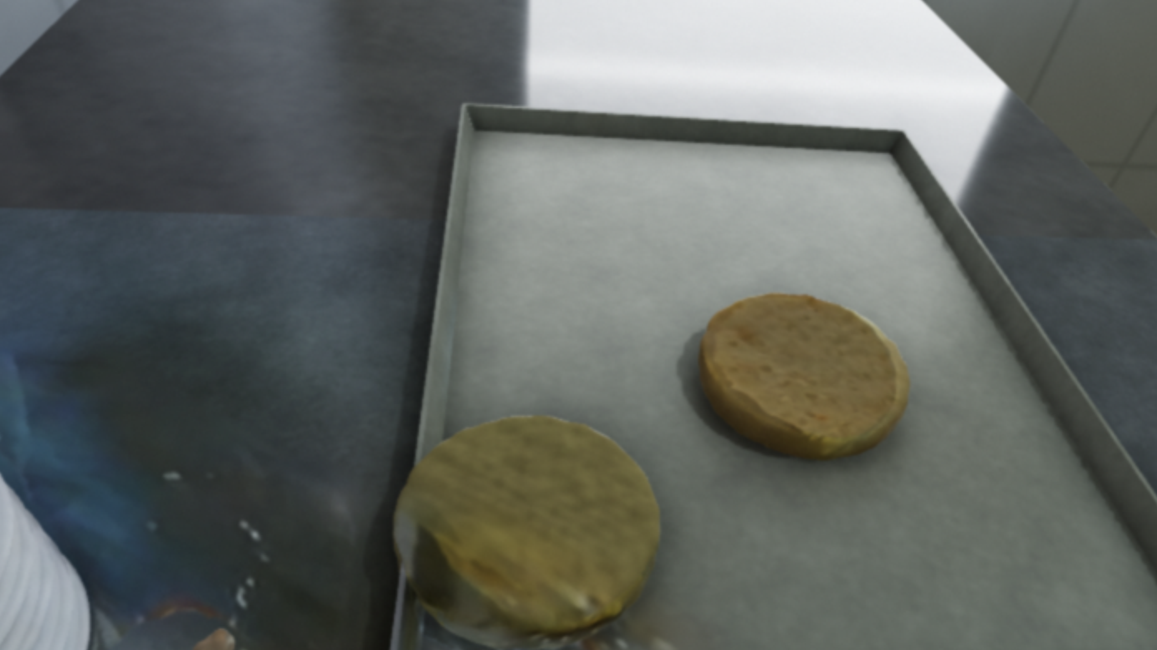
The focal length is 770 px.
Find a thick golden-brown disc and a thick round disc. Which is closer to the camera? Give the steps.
Thick golden-brown disc: at (758, 348), depth ≈ 29.8 cm
Thick round disc: at (497, 566), depth ≈ 21.9 cm
Comparison: 21.9 < 29.8
Closer to the camera: thick round disc
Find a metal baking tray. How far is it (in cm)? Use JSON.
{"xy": [662, 215], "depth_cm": 37.9}
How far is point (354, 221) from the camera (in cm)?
35.3
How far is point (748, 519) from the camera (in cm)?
25.7
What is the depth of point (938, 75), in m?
0.550
